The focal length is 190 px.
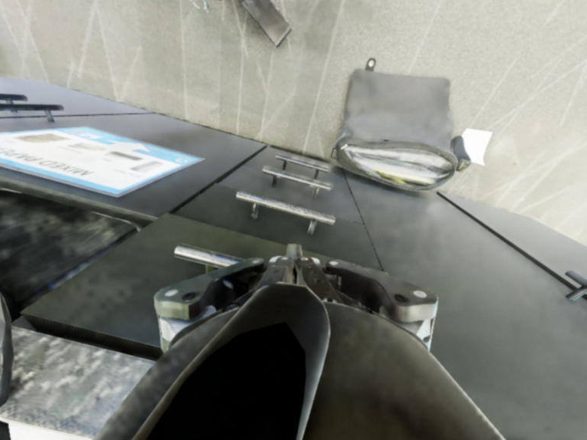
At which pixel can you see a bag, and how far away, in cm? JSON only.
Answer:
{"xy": [401, 119], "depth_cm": 67.9}

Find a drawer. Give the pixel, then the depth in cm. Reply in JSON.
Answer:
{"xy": [334, 207], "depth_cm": 41.3}

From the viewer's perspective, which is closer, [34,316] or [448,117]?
[34,316]

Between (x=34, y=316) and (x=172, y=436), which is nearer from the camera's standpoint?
(x=172, y=436)

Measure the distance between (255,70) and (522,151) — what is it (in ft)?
3.58

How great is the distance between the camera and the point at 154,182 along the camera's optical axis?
315 mm

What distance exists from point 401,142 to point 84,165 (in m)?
0.74

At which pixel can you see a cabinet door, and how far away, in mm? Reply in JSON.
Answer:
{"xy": [525, 229], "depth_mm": 602}

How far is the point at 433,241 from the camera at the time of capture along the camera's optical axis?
388mm

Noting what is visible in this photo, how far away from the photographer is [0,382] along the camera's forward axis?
0.310 ft

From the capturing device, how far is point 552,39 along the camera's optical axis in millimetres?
588

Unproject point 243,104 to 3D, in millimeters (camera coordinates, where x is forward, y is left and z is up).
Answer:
(765, 205, 469)

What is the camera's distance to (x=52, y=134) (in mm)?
366

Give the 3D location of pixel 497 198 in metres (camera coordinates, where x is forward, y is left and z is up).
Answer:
(0.848, -0.919, 0.093)

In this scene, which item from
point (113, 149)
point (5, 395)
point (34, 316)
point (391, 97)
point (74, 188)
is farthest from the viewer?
point (391, 97)

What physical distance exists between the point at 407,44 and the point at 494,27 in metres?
0.25

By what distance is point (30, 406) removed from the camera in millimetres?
91

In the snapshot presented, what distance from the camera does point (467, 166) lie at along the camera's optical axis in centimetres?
58.6

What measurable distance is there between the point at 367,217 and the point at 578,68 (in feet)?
3.06

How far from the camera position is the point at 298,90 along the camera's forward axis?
2.357ft
